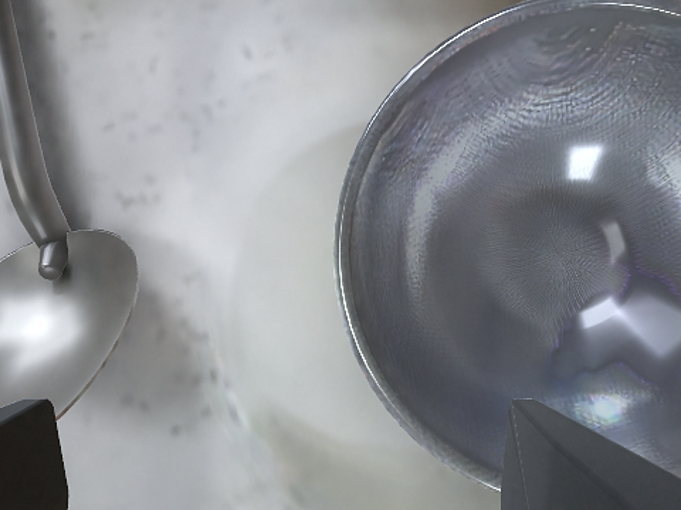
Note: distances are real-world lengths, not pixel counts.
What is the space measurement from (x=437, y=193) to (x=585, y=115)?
57 mm

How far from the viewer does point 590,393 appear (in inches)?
10.12

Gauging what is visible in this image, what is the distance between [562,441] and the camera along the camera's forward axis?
63 millimetres

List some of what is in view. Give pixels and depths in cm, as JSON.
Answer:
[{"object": "silver steel ladle", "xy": [58, 278], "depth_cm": 30.5}]

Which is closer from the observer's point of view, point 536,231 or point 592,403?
point 592,403

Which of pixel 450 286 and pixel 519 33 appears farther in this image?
pixel 450 286

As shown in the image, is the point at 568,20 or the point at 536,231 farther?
the point at 536,231

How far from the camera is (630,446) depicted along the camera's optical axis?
0.23 meters

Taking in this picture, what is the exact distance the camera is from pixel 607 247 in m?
0.28

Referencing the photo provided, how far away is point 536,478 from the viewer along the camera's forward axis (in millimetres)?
69

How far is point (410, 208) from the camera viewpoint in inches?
10.34

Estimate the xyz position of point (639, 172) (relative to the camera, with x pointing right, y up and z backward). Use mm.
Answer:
(104, 29, -269)

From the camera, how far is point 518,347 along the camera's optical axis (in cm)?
27.3

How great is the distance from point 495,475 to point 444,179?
102mm

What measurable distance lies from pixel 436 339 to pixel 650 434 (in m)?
0.07

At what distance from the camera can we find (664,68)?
0.24m

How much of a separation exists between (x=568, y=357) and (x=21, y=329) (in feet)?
0.66

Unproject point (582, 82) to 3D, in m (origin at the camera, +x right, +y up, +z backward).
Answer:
(0.080, 0.057, -0.255)
